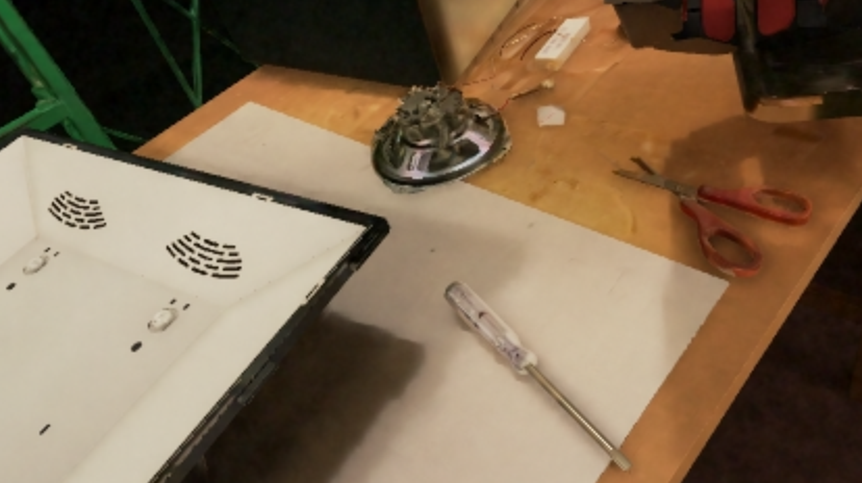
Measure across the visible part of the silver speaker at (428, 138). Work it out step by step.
Actual span ≈ 12.0 cm
Edges: (370, 153), (503, 120)
Apparent span = √((503 − 370)² + (153 − 120)²) = 137 px
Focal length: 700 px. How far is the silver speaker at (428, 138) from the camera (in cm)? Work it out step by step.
Distance = focal length × actual span / apparent span = 700 × 12.0 / 137 = 61.3 cm
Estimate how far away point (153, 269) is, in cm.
47.6
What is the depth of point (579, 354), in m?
0.413
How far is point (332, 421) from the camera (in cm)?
41.6
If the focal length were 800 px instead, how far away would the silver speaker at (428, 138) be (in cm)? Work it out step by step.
Distance = focal length × actual span / apparent span = 800 × 12.0 / 137 = 70.1 cm
